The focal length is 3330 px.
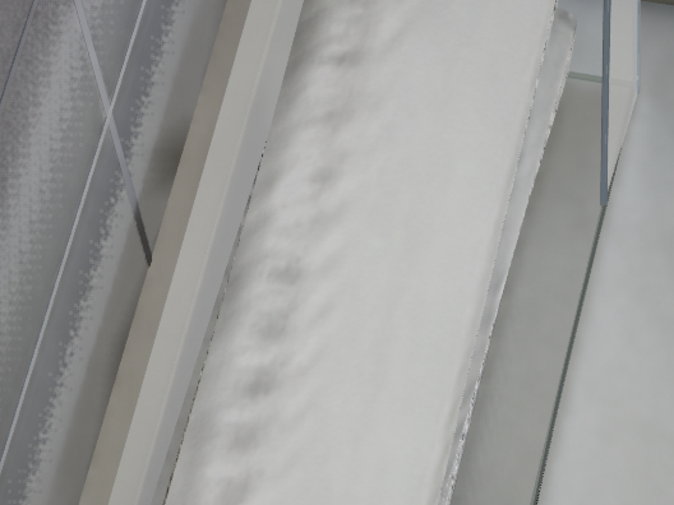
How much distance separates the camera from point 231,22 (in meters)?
1.167

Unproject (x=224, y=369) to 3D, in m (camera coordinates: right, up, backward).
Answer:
(-0.034, -0.035, -0.996)

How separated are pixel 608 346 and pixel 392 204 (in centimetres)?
21.5

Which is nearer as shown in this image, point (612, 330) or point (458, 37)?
point (458, 37)

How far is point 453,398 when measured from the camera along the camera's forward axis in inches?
39.50

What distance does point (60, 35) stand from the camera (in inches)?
38.08

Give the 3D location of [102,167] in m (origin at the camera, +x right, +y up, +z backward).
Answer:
(-0.073, 0.027, -1.040)

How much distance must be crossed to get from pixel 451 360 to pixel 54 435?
0.423 ft

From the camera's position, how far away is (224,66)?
1159mm

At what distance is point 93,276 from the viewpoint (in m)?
1.052

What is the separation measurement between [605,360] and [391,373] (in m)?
0.228

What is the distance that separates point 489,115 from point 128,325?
0.493 ft

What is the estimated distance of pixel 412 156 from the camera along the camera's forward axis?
102.7 centimetres

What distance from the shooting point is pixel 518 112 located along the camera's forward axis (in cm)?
105.0

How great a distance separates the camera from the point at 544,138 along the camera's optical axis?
3.587ft

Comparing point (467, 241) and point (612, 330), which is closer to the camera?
point (467, 241)

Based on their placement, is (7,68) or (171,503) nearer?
(7,68)

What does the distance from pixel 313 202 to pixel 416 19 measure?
0.073m

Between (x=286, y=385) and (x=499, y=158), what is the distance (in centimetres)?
10.8

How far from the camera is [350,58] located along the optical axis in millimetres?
1043

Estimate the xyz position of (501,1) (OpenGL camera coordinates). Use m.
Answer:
(0.052, 0.080, -1.059)

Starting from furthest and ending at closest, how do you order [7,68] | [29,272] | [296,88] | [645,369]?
1. [645,369]
2. [296,88]
3. [29,272]
4. [7,68]

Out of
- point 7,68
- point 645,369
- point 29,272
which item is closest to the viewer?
point 7,68
